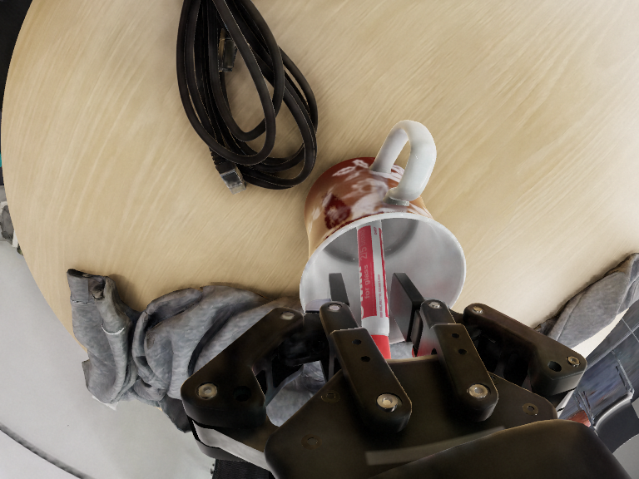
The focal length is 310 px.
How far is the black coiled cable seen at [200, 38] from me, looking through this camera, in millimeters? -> 155 mm
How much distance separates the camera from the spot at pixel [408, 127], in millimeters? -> 137 mm
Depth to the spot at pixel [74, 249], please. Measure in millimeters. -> 254 mm
